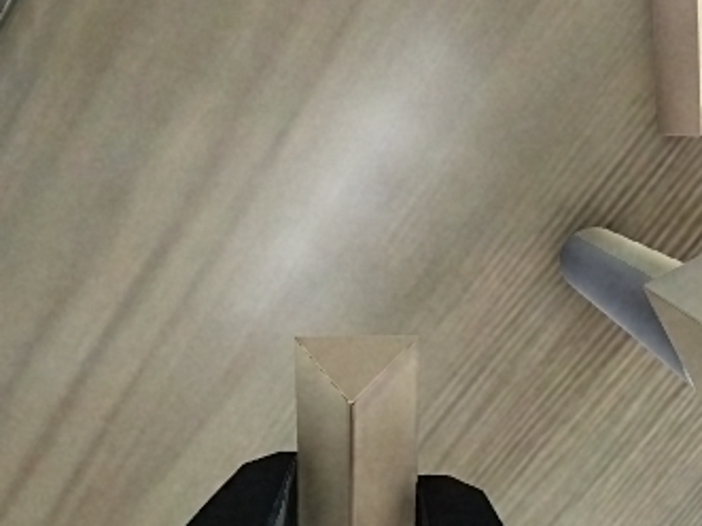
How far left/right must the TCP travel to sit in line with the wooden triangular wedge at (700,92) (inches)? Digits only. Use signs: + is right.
4.8
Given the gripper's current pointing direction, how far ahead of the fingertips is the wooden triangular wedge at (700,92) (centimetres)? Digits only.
8.8
